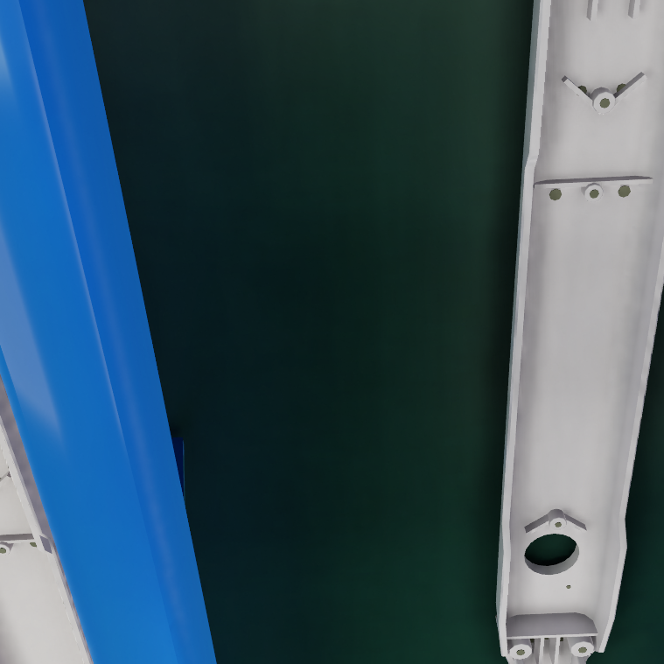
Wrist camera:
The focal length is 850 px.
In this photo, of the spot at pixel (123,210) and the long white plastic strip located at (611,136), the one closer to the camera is the spot at pixel (123,210).
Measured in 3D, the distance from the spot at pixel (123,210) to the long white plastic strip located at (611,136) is 9.7 centimetres.
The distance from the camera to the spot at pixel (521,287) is 16.4 centimetres.
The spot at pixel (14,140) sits 8.0 centimetres from the camera.
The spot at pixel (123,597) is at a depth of 11.3 centimetres.
